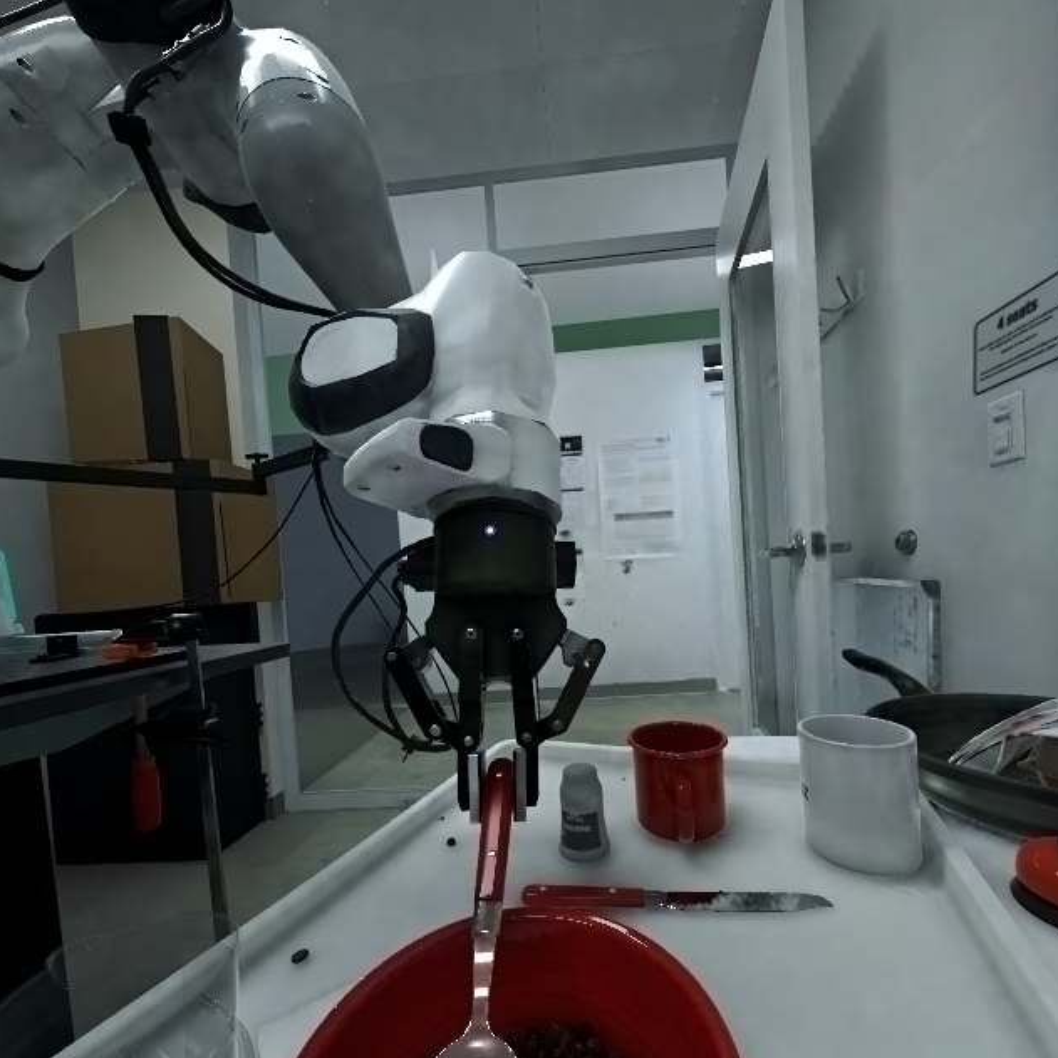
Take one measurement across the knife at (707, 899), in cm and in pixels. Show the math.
Physical size ≈ 21.2 cm
Edge pixels: (521, 894), (833, 904)
Apparent size = √((833 - 521)² + (904 - 894)²) = 312 px
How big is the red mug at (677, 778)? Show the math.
Physical size ≈ 11.2 cm
Edge pixels: (677, 721), (677, 841)
Apparent size = 841 - 721 = 120 px
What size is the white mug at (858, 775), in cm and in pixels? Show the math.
Physical size ≈ 12.2 cm
Edge pixels: (856, 716), (863, 873)
Apparent size = √((863 - 856)² + (873 - 716)²) = 157 px
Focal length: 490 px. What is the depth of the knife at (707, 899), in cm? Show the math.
Distance from the camera = focal length · physical size / apparent size = 490 · 21.2 / 312 = 33.3 cm
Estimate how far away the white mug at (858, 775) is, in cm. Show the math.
Distance from the camera = focal length · physical size / apparent size = 490 · 12.2 / 157 = 38.1 cm
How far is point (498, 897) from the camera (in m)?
0.22
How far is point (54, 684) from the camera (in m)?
0.42
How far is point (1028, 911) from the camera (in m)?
0.32
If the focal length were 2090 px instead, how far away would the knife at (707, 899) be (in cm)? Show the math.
Distance from the camera = focal length · physical size / apparent size = 2090 · 21.2 / 312 = 142.0 cm
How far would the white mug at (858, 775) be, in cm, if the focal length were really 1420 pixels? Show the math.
Distance from the camera = focal length · physical size / apparent size = 1420 · 12.2 / 157 = 110.3 cm
